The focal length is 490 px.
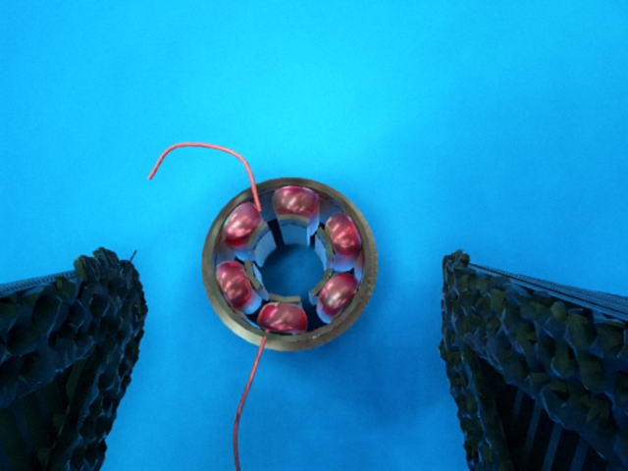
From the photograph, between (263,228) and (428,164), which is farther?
(428,164)

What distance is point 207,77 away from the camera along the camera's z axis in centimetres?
13.2

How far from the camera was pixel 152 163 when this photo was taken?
12.7cm

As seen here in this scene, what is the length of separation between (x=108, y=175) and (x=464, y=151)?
9.2cm

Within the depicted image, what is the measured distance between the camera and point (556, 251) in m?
0.122

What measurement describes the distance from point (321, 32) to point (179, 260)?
0.073 meters

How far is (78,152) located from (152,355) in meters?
0.056

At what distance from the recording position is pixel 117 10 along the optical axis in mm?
137

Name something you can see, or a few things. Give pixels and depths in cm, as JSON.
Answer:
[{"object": "red wound stator", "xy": [245, 220], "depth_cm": 9.6}]

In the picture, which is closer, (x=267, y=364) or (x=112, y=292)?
(x=112, y=292)

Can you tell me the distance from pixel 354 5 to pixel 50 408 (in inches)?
4.79

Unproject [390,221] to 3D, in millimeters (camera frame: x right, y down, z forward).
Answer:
(19, -4, 124)

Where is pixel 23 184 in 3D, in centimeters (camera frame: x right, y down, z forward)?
(-7.4, -1.3, 12.5)

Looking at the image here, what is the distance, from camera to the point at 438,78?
133 millimetres

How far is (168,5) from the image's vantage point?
0.137 m

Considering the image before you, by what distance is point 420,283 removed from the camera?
0.120 m

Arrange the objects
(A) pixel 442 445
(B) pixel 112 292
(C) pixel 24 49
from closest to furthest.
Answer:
(B) pixel 112 292, (A) pixel 442 445, (C) pixel 24 49

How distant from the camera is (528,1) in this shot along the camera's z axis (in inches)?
5.44
